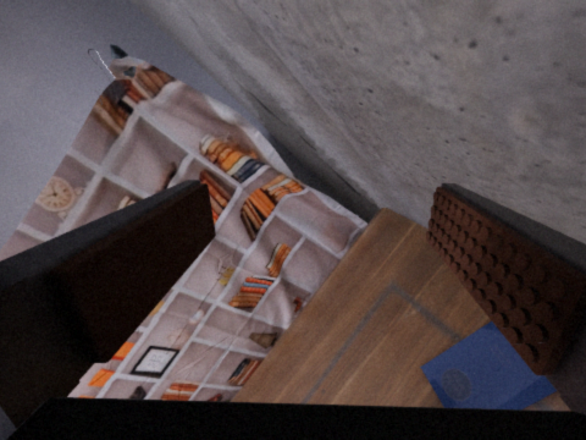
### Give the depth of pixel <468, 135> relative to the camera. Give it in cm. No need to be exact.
32 cm

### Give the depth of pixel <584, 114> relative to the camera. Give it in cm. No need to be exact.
20 cm

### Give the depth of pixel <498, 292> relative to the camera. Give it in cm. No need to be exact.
5 cm

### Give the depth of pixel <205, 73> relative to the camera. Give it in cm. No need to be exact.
133 cm

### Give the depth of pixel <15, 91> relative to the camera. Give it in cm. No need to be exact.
113 cm

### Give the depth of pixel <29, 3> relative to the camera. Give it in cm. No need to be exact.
106 cm

